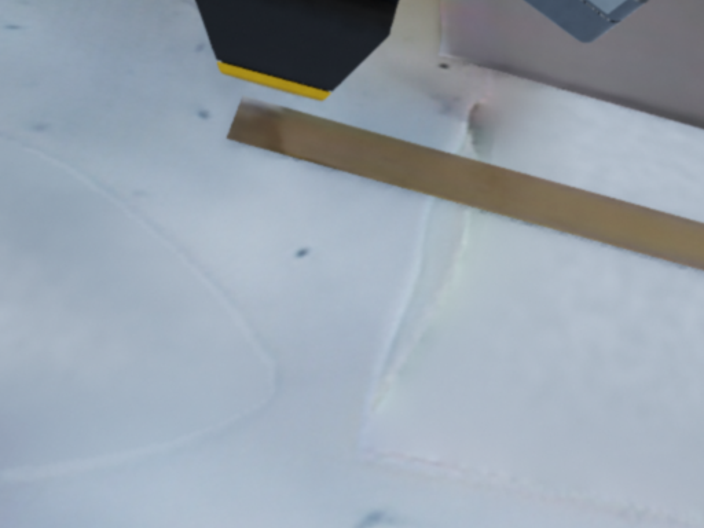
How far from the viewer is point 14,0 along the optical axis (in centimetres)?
42.2

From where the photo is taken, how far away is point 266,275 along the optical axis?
1.211 ft

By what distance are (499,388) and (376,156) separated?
0.101 m

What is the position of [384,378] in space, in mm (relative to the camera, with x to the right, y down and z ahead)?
(10, 36, 355)

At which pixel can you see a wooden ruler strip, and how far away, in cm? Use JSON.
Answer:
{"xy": [644, 222], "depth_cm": 41.5}

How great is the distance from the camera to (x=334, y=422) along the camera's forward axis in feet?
1.122

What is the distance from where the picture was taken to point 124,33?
42.3 cm

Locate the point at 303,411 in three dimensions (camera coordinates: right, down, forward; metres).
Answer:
(-0.015, 0.045, 0.342)

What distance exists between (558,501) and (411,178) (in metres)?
0.128

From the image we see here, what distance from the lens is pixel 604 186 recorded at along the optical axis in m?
0.424

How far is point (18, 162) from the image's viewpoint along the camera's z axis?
0.376 meters

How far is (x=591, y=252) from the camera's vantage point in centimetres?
40.3

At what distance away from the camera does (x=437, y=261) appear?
38.7 cm
